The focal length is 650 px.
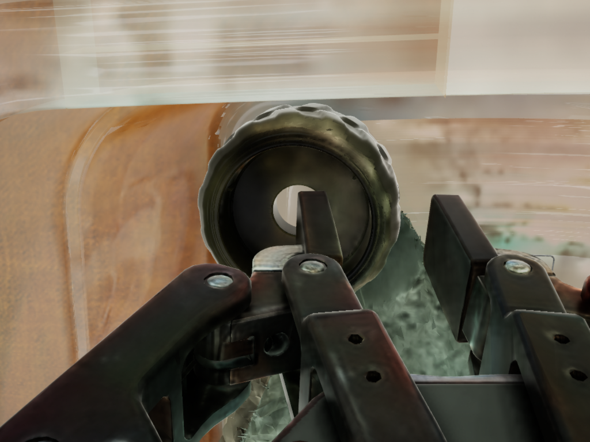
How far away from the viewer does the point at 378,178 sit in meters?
0.18

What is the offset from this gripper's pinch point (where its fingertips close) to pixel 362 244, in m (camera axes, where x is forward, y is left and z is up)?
(0.014, 0.001, -0.005)

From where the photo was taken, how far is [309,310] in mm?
113

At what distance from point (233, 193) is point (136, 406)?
0.11 m

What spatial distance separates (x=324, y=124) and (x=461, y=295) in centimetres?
6.1

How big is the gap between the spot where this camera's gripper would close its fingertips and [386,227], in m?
0.007

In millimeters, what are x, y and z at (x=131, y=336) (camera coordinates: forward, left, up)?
(104, 26, -19)

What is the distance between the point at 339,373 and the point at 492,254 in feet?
0.21

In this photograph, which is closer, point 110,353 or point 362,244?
point 110,353

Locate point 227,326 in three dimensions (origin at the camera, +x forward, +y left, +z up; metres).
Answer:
(0.121, 0.013, -0.019)

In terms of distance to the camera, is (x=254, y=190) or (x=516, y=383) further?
(x=254, y=190)

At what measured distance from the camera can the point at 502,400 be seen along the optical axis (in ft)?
0.32

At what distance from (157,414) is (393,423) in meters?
0.04

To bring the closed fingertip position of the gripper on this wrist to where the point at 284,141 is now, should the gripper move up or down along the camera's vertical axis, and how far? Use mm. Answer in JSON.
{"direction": "up", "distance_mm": 23}

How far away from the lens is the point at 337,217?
0.625 feet

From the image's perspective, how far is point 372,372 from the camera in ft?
0.30

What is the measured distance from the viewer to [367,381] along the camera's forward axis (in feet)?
0.30

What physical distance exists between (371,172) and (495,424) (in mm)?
92

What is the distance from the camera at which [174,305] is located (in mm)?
113

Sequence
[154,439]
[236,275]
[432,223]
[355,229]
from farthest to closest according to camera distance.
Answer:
[355,229]
[432,223]
[236,275]
[154,439]

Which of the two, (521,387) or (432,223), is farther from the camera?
(432,223)

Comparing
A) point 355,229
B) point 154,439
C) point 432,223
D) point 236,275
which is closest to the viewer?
point 154,439

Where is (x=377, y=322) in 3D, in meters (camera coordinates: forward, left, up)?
(0.104, -0.013, -0.016)

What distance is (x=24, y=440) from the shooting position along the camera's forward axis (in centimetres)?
8.3

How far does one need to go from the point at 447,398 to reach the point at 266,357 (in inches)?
1.61

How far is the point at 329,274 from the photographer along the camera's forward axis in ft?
0.41

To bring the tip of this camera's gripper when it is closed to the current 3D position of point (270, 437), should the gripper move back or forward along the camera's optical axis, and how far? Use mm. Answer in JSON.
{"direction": "forward", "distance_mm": 32}
